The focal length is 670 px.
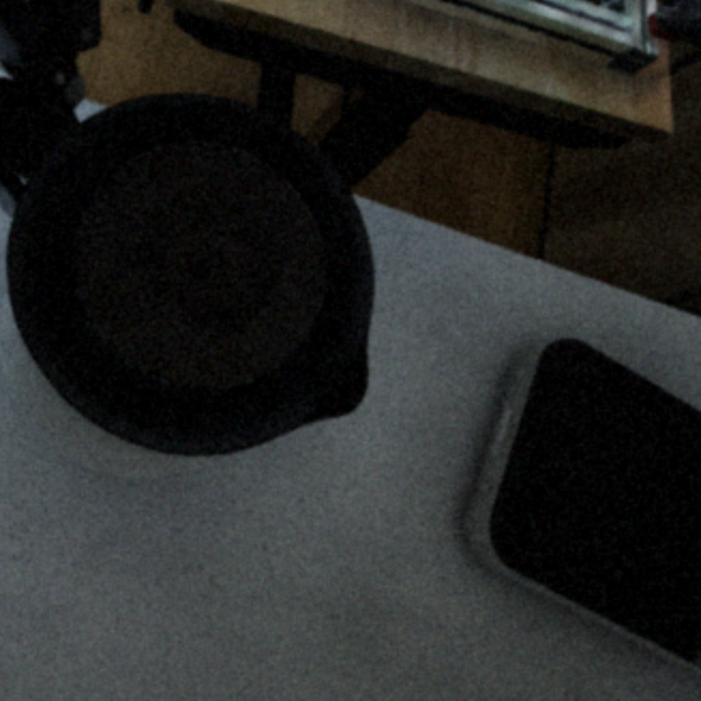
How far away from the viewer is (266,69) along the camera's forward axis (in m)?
1.41

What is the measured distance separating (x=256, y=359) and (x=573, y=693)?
40.6 centimetres

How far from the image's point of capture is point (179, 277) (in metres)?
0.23

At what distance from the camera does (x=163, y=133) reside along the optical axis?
244 millimetres

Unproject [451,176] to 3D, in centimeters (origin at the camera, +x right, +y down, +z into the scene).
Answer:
(23.7, -44.0, 170.8)

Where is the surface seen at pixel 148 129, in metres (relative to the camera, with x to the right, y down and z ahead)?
(-0.077, -0.084, 0.240)

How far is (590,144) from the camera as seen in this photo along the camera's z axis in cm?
89.0

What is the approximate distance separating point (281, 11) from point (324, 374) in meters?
0.53

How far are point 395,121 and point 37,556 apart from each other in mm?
688

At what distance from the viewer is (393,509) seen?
47.3 centimetres

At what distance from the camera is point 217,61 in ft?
4.90

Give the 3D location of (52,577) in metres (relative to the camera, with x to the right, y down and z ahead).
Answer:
(-0.175, 0.131, 0.375)

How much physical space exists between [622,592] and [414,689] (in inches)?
6.03

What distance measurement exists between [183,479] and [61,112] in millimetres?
253

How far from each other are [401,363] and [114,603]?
24.9 cm

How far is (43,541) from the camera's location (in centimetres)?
37.6

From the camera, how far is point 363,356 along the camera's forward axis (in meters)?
0.25

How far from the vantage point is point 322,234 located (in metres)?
0.27
